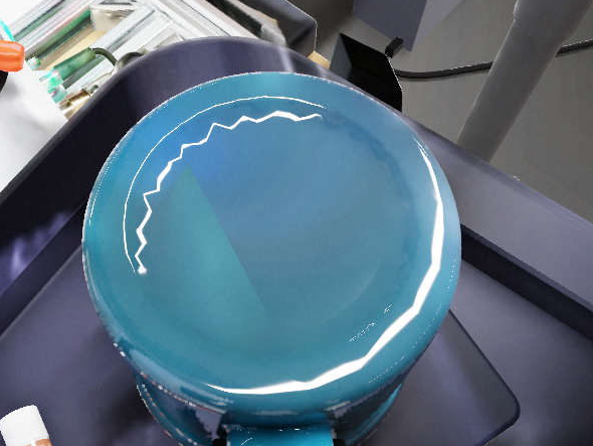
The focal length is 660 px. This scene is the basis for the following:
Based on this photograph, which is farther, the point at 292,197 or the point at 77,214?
the point at 77,214

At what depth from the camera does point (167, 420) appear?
0.717ft

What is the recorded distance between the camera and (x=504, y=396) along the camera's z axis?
0.267 meters

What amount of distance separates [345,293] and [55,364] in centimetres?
21.9

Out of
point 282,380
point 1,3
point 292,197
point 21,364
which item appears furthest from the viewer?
point 1,3

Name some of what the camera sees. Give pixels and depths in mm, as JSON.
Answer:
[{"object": "white marker", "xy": [29, 423], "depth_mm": 299}, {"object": "mug", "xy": [241, 316], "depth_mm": 154}]

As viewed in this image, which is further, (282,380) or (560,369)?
(560,369)

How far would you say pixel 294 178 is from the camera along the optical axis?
171 mm

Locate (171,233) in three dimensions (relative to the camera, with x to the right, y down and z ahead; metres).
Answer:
(-0.031, 0.003, 0.163)

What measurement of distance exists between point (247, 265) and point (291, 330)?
2.0 centimetres

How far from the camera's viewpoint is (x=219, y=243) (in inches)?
6.39

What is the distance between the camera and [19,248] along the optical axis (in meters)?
0.325

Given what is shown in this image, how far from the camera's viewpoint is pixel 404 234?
16.5 centimetres

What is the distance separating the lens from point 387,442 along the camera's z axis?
260 millimetres

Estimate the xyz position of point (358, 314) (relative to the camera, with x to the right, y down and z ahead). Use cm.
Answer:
(1.5, 2.2, 15.6)

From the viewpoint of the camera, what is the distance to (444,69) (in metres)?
1.633

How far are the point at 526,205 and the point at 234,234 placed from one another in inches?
8.47

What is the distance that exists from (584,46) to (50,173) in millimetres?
1651
